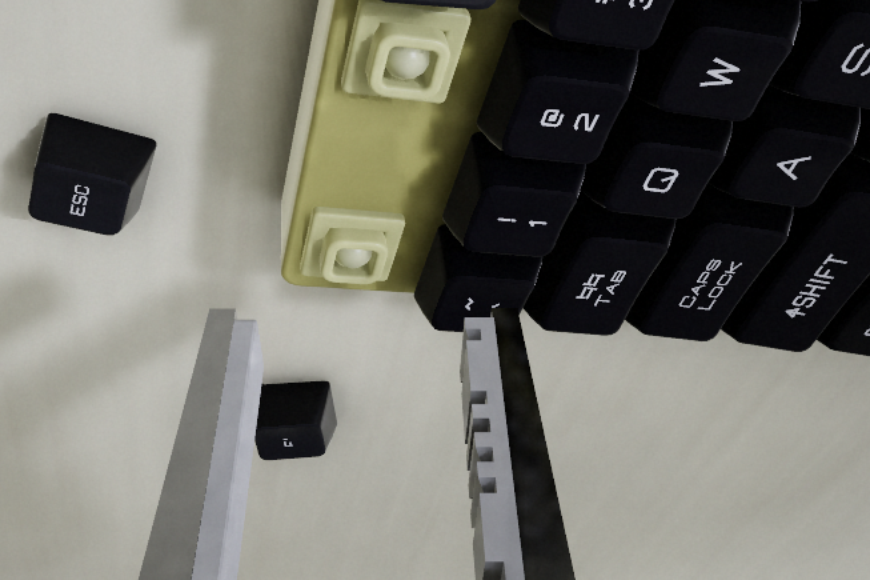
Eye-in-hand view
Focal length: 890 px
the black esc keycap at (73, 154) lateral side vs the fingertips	left
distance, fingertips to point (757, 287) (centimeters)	7
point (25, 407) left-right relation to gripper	left
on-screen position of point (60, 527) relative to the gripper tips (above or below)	below
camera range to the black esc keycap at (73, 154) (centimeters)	14
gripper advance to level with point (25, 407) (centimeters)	4
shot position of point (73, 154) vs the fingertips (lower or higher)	higher
